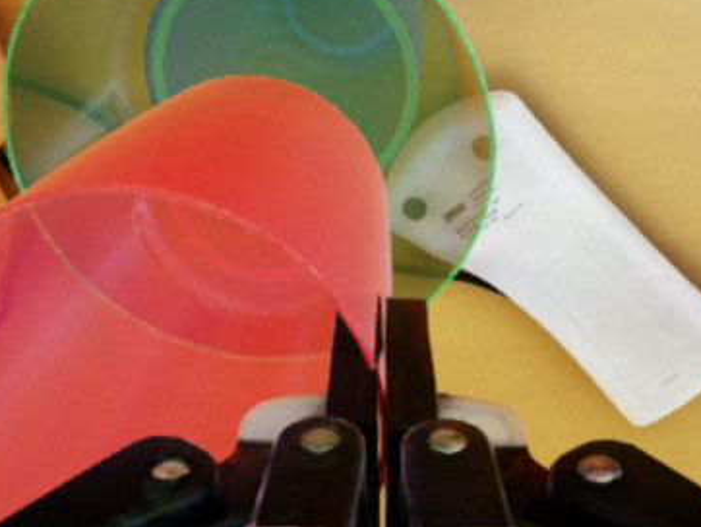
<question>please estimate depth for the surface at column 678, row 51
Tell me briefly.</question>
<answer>Looks like 380mm.</answer>
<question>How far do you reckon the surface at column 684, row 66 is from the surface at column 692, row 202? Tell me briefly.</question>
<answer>Somewhere around 49mm.</answer>
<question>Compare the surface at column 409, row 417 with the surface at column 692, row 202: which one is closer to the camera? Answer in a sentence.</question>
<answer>The nearer one is the surface at column 409, row 417.</answer>
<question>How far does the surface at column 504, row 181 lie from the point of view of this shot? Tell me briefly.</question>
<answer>382mm.</answer>
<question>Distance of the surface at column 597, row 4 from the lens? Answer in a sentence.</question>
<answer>I'd say 378mm.</answer>
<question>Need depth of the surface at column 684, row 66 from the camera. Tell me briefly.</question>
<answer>About 382mm from the camera.</answer>
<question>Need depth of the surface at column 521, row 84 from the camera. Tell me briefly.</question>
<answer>396mm or so.</answer>
